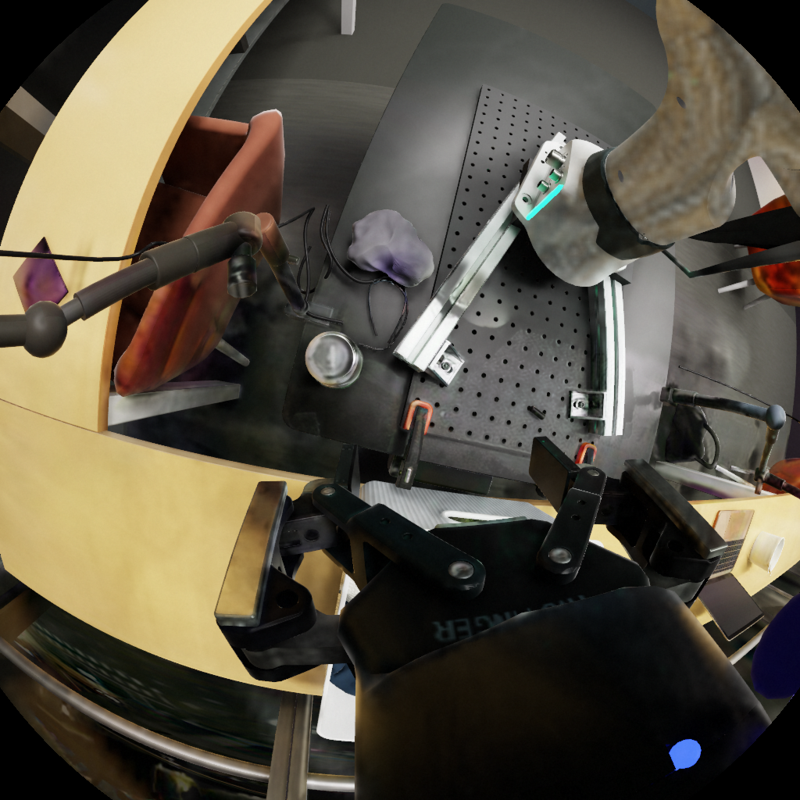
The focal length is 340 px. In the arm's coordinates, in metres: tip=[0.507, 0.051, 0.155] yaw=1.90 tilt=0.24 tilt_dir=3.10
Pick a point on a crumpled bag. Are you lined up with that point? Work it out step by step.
Crumpled bag: pixel (399, 241)
Where the gripper would land: (392, 403)
Error right in the picture ≈ 0.010 m
Error up in the picture ≈ 0.196 m
Picture right, in the arm's axes = (cos(yaw), sin(yaw)) = (cos(1.90), sin(1.90)) = (-0.323, 0.946)
Picture up, in the arm's axes = (-sin(yaw), cos(yaw)) = (-0.946, -0.323)
Move = error right * picture right + error up * picture up = 0.010 * (-0.323, 0.946) + 0.196 * (-0.946, -0.323) = (-0.189, -0.054) m
New position = tip + move = (0.507, 0.051) + (-0.189, -0.054) = (0.318, -0.003) m
Distance to move = sqrt((-0.189)^2 + (-0.054)^2) = 0.197 m
Lined up (within 0.02 m)? 0.197 >= 0.02, so no
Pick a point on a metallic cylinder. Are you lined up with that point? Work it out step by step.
Metallic cylinder: pixel (340, 351)
Where the gripper would land: (392, 403)
Error right in the picture ≈ -0.058 m
Error up in the picture ≈ 0.061 m
Picture right, in the arm's axes = (cos(yaw), sin(yaw)) = (cos(1.90), sin(1.90)) = (-0.323, 0.946)
Picture up, in the arm's axes = (-sin(yaw), cos(yaw)) = (-0.946, -0.323)
Move = error right * picture right + error up * picture up = -0.058 * (-0.323, 0.946) + 0.061 * (-0.946, -0.323) = (-0.039, -0.075) m
New position = tip + move = (0.507, 0.051) + (-0.039, -0.075) = (0.468, -0.024) m
Distance to move = sqrt((-0.039)^2 + (-0.075)^2) = 0.085 m
Lined up (within 0.02 m)? 0.085 >= 0.02, so no
